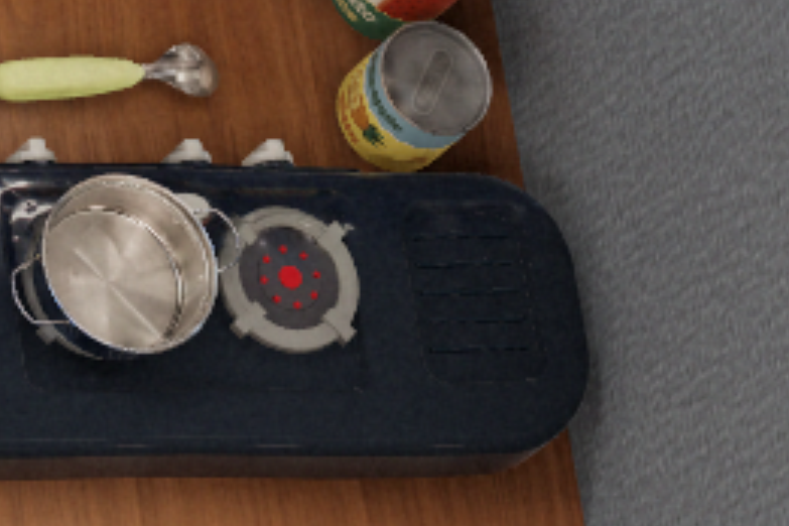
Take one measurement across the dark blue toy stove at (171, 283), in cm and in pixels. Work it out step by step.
Actual size ≈ 17.5 cm
Edges: (169, 154), (175, 477)
Size in pixels = √((175 - 169)² + (477 - 154)²) = 323 px
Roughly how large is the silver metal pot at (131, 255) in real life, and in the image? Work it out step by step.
Actual size ≈ 9.8 cm
Edges: (45, 224), (211, 312)
Size in pixels = √((211 - 45)² + (312 - 224)²) = 188 px
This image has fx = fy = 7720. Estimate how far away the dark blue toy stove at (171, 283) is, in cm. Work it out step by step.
Depth = focal length · actual size / size in pixels = 7720 · 17.5 / 323 = 418.3 cm
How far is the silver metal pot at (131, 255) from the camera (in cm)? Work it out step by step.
Depth = focal length · actual size / size in pixels = 7720 · 9.8 / 188 = 402.4 cm
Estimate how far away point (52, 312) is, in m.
3.99
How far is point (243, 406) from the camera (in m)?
4.03
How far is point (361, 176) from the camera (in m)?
4.12
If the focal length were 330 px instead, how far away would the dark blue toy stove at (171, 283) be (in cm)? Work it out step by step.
Depth = focal length · actual size / size in pixels = 330 · 17.5 / 323 = 17.9 cm
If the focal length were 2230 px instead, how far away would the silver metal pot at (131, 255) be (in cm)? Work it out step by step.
Depth = focal length · actual size / size in pixels = 2230 · 9.8 / 188 = 116.2 cm
